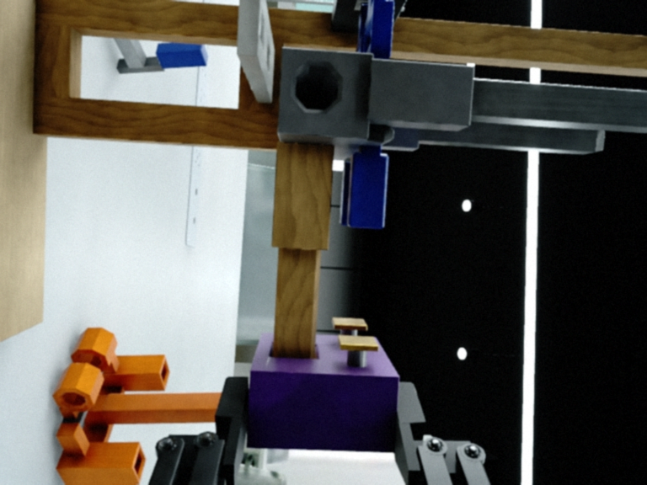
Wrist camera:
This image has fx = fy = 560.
the orange bracket at <98, 382> vs the blue bar at <366, 201> depth delta: 0.134 m.
point <164, 362> vs point <278, 148> depth delta: 0.193 m.
point <72, 457> vs point <593, 105> depth delta: 0.154 m.
dist the purple block at <297, 391> to the blue bar at <366, 201>: 0.061 m.
camera range to point <101, 114>: 0.230 m.
the purple block at <297, 391> distance from viewpoint: 0.166 m.
sensor-to-point <305, 125> distance: 0.151 m.
